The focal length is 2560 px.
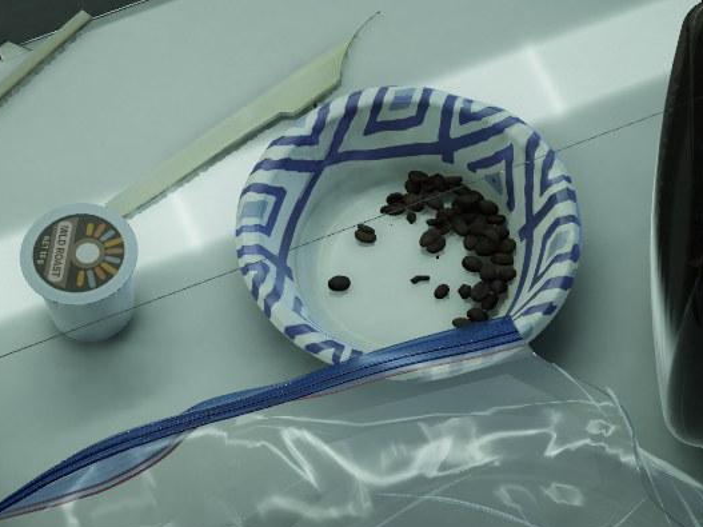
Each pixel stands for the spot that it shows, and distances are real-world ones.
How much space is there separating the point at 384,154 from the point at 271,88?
6.9 centimetres

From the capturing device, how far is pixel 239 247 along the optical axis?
1125 millimetres

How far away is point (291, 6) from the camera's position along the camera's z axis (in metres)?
1.232

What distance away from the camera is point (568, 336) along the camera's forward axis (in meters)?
1.138

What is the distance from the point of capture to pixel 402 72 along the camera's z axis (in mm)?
1211

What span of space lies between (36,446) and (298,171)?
0.556 ft

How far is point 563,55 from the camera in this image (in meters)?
1.212

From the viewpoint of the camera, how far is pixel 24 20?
7.500 ft

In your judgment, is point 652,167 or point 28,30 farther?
point 28,30

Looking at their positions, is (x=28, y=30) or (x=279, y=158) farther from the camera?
(x=28, y=30)

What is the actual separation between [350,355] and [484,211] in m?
0.111

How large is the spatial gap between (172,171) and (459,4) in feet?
0.535

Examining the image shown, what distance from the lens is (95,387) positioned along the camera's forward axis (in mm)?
1134

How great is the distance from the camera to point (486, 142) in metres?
1.158

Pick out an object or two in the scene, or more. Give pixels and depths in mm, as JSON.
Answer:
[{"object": "wooden knife", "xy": [194, 159], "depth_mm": 1187}, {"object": "white coffee pod", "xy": [64, 248], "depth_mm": 1114}]

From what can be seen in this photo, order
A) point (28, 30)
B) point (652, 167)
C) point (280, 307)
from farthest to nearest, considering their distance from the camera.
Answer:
point (28, 30)
point (652, 167)
point (280, 307)

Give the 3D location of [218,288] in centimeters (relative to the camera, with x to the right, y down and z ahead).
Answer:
(-6.0, 1.1, 115.7)

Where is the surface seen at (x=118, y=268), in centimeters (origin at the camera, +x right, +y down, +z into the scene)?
(-10.1, 0.2, 110.8)
